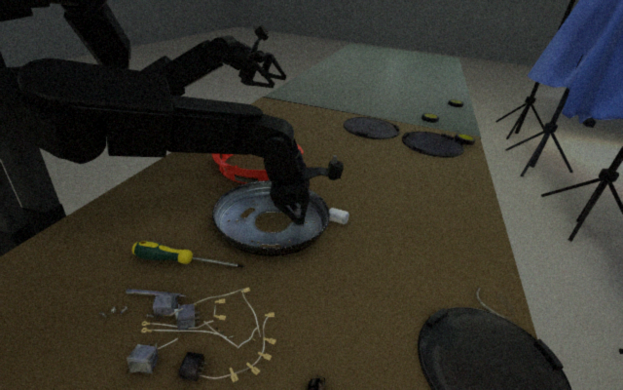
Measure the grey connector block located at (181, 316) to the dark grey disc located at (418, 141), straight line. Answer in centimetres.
94.4
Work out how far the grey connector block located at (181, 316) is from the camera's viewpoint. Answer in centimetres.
49.1
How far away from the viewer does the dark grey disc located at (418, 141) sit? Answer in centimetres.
116.9
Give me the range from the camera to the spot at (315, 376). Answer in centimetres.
45.6
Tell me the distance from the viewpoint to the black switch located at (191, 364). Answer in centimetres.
43.5
